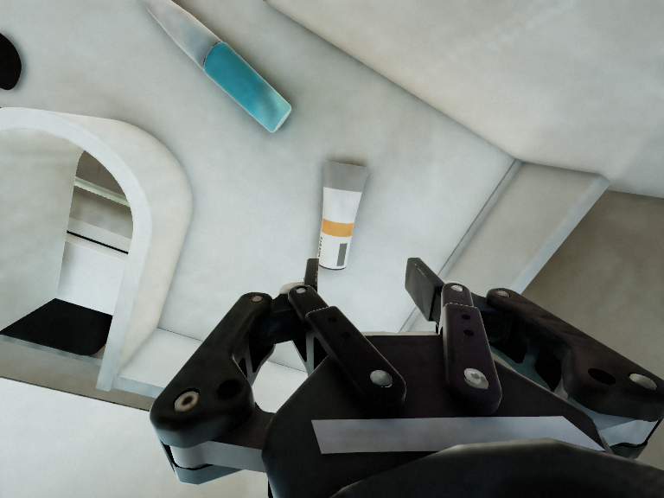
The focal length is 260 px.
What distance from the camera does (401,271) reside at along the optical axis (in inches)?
11.40

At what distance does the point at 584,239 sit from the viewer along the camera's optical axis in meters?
0.230

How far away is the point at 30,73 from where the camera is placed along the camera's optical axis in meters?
0.201

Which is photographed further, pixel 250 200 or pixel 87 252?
pixel 87 252

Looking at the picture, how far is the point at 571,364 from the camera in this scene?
0.269ft

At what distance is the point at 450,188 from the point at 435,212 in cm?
2.7

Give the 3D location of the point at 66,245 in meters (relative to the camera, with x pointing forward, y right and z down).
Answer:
(0.287, -0.291, -0.004)

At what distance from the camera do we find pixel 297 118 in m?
0.227

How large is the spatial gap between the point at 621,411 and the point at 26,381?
87.7 centimetres

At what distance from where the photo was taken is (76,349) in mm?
463

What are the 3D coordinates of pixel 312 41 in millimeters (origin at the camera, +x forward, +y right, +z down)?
(208, -15, -164)

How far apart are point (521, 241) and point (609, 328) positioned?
0.083 meters

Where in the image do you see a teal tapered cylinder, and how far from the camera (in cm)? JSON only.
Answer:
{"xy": [246, 91], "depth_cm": 19.3}

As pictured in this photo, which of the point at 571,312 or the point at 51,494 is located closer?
the point at 51,494

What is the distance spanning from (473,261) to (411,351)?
21.6 cm

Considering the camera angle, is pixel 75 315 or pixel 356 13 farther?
pixel 75 315

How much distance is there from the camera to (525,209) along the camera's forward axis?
23.7 centimetres

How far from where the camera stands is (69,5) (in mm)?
189
